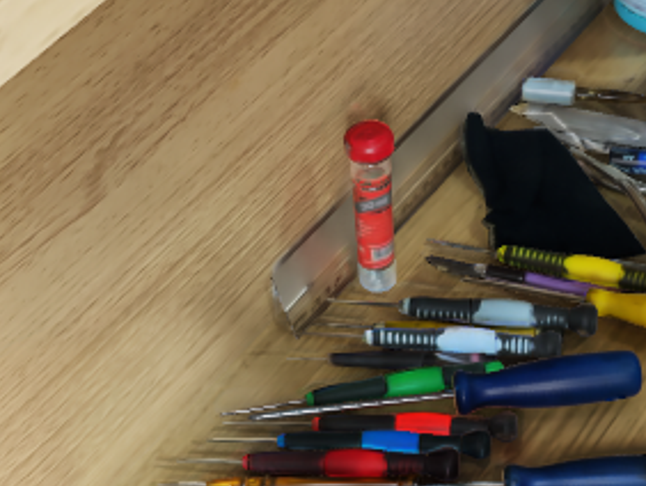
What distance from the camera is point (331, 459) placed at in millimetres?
1008

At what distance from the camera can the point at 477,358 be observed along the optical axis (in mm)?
1058

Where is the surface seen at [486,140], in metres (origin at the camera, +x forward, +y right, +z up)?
(1.180, 0.088, 0.055)

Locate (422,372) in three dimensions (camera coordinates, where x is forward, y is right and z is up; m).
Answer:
(1.046, 0.047, -0.062)

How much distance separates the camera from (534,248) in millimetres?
1124

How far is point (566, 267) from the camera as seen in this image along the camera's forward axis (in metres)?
1.100

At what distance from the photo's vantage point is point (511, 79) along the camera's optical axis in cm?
122.4

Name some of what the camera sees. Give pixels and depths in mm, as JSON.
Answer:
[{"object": "long navy handled screwdriver", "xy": [619, 468], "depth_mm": 982}, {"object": "blue handled screwdriver", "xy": [548, 379], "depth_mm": 1027}]

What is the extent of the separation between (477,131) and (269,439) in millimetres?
242

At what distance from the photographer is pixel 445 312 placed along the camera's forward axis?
1.084m

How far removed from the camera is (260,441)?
1.028 metres

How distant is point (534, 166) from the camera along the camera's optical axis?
1163mm
